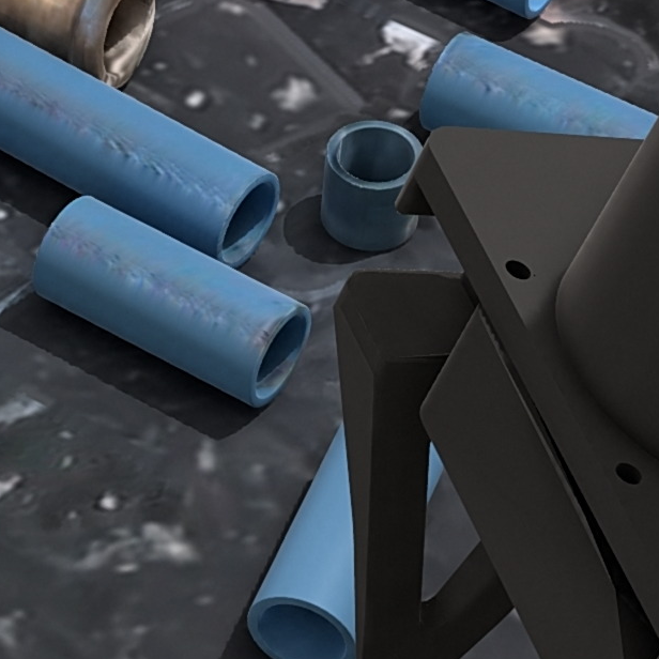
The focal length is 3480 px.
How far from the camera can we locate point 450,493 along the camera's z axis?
0.659 metres

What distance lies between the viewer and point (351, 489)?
0.550 metres

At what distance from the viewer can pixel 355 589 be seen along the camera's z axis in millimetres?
562

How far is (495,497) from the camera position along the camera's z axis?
495mm

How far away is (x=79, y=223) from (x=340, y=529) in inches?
3.48

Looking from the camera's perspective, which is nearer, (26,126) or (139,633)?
(139,633)

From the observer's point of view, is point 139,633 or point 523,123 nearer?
point 139,633

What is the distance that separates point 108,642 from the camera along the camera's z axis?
0.630m

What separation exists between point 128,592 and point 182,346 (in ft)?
0.168

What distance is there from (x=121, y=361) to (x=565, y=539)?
20.8 cm

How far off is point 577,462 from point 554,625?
2.3cm

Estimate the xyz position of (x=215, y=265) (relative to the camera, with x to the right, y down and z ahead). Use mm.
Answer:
(-22, -12, 666)

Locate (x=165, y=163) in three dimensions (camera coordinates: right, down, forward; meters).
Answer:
(-0.032, -0.033, 0.684)

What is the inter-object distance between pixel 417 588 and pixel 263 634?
0.231 feet

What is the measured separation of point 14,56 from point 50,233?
0.158ft

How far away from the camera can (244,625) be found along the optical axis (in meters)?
0.635

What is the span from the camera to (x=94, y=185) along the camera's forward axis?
691mm

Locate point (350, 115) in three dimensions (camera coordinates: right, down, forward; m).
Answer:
(0.004, -0.045, 0.727)

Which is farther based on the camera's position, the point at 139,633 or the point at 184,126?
the point at 184,126

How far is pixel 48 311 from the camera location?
2.243 feet

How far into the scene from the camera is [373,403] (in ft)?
1.724
